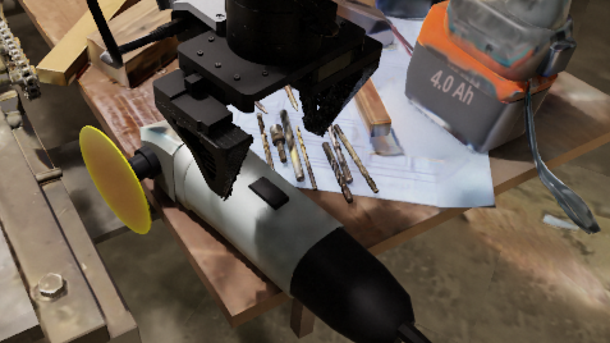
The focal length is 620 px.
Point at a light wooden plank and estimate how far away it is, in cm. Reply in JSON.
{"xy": [69, 64], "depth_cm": 64.3}
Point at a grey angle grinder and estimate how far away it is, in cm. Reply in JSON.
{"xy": [336, 266], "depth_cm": 42.2}
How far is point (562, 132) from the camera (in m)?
0.618
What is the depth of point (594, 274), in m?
1.606
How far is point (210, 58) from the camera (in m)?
0.355
